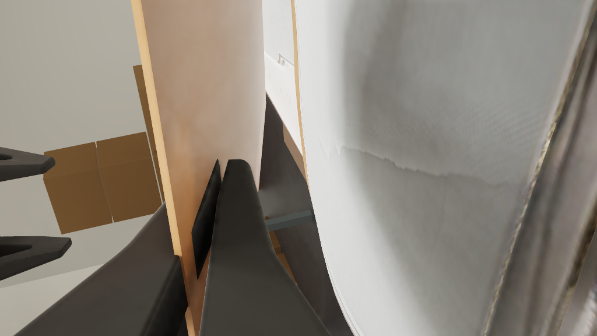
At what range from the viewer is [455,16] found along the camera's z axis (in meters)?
0.153

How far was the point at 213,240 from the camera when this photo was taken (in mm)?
88

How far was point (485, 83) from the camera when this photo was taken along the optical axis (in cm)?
14.5

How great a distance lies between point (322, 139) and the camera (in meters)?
0.281

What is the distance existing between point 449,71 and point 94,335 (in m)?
0.112

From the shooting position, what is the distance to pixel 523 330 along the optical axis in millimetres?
155

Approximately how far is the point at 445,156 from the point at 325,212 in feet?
0.480

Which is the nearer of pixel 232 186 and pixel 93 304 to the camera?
pixel 93 304

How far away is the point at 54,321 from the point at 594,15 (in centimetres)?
9.3

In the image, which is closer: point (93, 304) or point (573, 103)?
point (93, 304)

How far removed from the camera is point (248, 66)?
171 millimetres

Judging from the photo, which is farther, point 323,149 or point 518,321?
point 323,149

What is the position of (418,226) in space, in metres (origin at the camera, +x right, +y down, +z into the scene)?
(0.033, 0.016, 0.191)

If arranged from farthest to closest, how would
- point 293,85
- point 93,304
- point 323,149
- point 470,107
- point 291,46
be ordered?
point 293,85
point 291,46
point 323,149
point 470,107
point 93,304

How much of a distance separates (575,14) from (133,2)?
0.269 feet

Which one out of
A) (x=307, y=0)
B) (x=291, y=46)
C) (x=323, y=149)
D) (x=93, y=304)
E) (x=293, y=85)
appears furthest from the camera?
(x=293, y=85)

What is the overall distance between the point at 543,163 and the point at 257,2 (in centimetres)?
10.1

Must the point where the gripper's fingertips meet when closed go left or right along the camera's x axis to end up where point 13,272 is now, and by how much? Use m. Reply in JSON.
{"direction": "left", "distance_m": 0.102}

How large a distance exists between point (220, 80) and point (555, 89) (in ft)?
0.196

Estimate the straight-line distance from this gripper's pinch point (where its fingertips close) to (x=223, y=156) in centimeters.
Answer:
0.6

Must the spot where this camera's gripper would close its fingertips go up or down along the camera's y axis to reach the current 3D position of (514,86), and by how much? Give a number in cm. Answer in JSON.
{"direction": "up", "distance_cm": 1.9}

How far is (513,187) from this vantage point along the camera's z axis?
14.2 centimetres

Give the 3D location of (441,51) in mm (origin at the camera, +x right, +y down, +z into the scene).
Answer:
(33, -27, 161)

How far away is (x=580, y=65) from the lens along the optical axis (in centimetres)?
12.1

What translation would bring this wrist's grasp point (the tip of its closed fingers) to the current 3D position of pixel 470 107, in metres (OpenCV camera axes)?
(0.050, -0.017, 0.030)

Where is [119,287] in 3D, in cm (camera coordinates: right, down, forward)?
(-2.0, 1.3, 7.7)

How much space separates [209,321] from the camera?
0.071 meters
